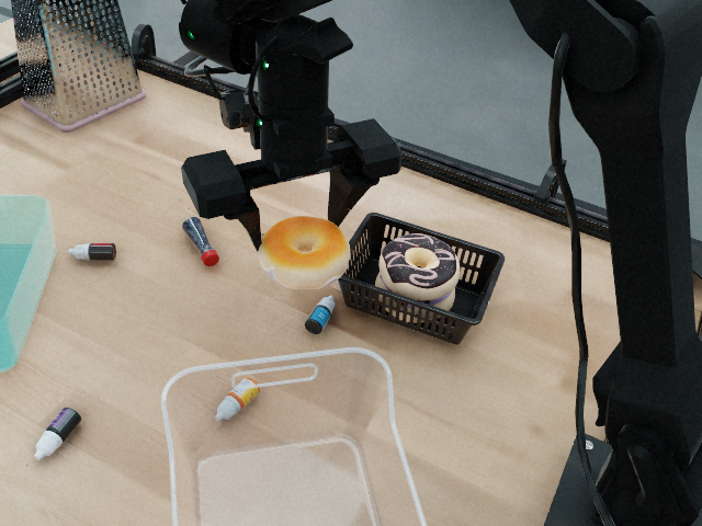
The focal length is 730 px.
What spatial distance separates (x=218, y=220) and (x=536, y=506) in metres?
0.46

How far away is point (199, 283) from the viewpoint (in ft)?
2.51

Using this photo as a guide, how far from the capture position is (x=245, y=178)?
617 millimetres

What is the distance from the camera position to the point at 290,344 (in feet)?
2.34

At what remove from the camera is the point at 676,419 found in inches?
18.02

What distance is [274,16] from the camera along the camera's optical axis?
51.6cm

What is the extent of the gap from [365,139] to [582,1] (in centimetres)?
30.4

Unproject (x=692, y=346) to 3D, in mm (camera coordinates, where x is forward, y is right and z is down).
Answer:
(473, 222, 54)

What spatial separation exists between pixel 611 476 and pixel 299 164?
343 mm

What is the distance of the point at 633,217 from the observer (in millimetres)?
423

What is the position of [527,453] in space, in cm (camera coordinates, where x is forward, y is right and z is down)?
(64.2, 15.5, 16.8)

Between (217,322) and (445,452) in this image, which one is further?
(217,322)

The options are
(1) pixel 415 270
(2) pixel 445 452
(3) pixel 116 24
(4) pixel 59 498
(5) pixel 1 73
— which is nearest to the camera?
(4) pixel 59 498

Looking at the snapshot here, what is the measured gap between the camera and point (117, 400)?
0.65m

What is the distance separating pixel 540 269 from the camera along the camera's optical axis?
821 mm

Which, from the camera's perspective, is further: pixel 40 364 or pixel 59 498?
pixel 40 364

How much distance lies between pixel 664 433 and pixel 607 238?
42.8cm
